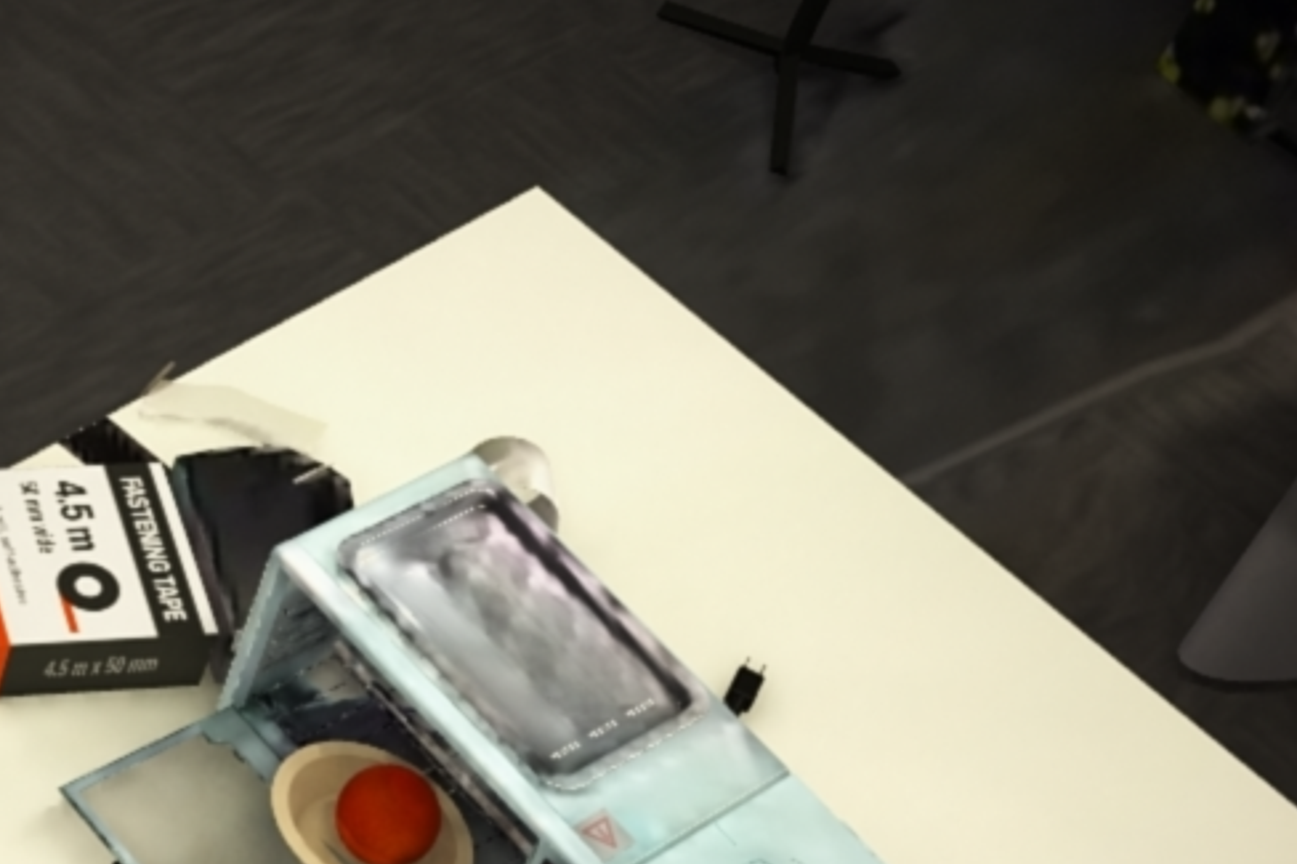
The red toy tomato at (378, 798) measures 7 cm across.
